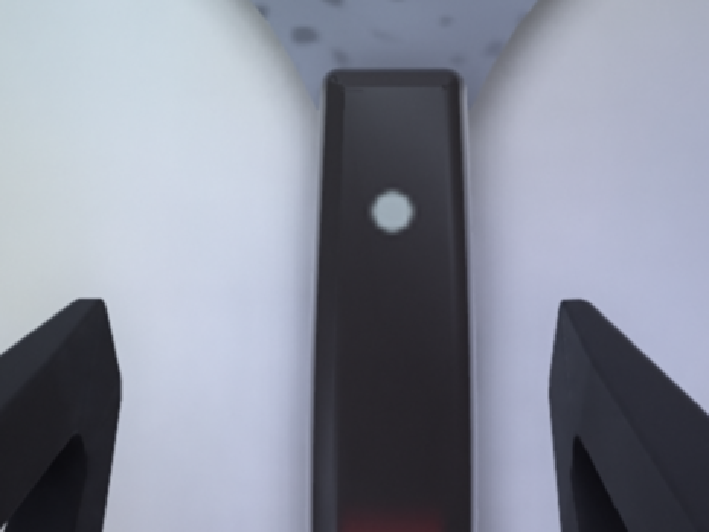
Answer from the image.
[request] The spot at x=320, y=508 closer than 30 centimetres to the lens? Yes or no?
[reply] yes
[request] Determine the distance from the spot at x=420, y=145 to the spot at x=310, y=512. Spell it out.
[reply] six centimetres
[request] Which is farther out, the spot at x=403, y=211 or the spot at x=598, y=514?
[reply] the spot at x=403, y=211
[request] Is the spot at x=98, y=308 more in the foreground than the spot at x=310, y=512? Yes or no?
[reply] yes
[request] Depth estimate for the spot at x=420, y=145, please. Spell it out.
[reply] fifteen centimetres
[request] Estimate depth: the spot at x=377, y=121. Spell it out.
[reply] fifteen centimetres
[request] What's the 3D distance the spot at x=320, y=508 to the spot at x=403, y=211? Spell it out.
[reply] five centimetres
